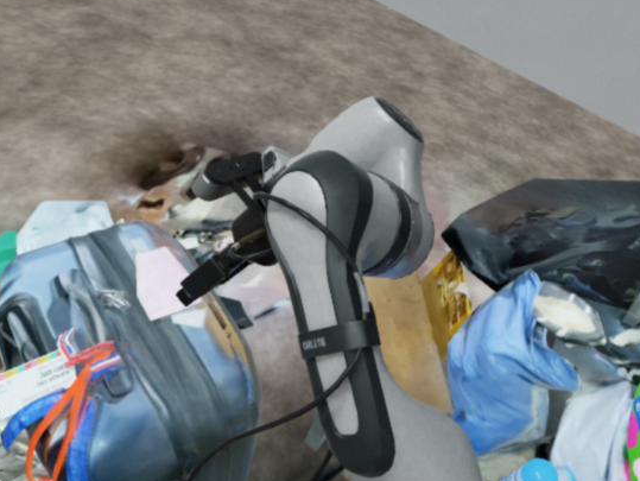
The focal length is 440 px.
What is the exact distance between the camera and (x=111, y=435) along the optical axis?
545 mm

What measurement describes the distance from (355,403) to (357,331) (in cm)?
5.2

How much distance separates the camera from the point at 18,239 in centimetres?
132.6

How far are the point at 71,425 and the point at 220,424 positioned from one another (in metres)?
0.168

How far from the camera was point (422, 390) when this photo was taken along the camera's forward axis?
103.6cm

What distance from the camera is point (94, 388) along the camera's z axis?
57.5 cm

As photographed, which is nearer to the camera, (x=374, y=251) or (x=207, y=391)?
(x=374, y=251)

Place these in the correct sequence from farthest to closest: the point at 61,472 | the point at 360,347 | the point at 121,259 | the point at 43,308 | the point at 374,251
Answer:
the point at 121,259 > the point at 43,308 > the point at 61,472 > the point at 374,251 > the point at 360,347

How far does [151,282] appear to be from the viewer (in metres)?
0.692

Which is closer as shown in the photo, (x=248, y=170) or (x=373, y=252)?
(x=373, y=252)

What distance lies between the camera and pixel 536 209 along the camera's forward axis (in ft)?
5.667

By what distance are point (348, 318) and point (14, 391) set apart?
467 mm

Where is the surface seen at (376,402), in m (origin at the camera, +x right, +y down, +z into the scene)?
(0.043, 0.118, 0.320)

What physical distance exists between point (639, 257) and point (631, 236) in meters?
0.181

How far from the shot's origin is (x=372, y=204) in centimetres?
35.2

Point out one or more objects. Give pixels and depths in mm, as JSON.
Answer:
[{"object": "blue plastic bag", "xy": [498, 405], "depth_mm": 1039}, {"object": "dark blue suitcase", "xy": [165, 421], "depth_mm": 566}]

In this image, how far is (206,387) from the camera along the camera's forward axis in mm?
606

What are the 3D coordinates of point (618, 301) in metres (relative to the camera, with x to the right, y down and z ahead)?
(0.906, 0.183, 1.269)
